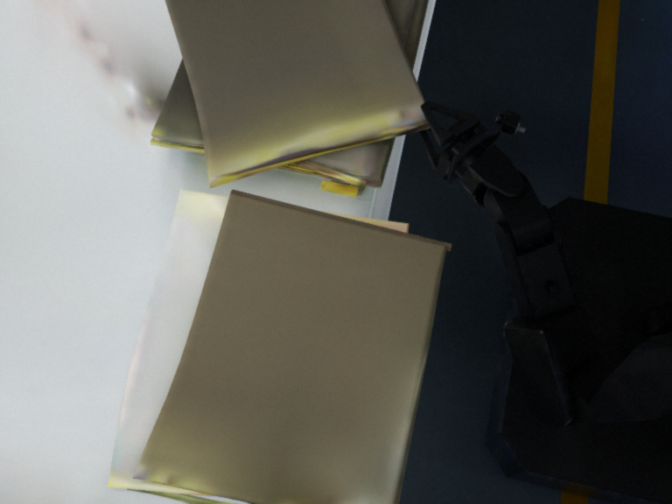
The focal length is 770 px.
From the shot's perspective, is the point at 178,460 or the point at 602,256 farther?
the point at 602,256

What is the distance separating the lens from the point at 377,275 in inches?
44.91

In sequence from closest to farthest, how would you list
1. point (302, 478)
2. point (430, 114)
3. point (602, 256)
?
1. point (302, 478)
2. point (430, 114)
3. point (602, 256)

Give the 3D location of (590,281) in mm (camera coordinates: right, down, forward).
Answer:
(543, 63, 1649)

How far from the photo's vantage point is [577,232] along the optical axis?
1688 millimetres

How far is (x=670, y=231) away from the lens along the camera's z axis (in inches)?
66.32

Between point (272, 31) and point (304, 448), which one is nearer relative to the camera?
point (304, 448)

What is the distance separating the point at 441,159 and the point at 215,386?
1.541ft

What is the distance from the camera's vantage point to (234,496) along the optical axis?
1036mm

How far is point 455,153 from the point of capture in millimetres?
1111

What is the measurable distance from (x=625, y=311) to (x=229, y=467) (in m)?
0.96

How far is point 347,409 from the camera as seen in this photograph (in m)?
1.07

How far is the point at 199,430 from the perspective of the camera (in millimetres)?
1069

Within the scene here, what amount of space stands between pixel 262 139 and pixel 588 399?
612 millimetres

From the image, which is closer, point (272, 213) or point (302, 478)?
point (302, 478)

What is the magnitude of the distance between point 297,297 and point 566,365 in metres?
0.40

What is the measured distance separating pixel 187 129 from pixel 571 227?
0.90m

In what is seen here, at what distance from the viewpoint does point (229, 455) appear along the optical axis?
1.05 m

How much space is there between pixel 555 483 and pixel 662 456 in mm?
220

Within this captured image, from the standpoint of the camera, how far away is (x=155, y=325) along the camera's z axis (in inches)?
44.69

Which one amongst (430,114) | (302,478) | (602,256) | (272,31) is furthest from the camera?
(602,256)

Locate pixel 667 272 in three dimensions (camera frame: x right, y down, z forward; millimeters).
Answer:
(709, 44, 1653)

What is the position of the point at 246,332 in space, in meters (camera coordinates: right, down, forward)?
(-0.129, 0.117, 1.114)
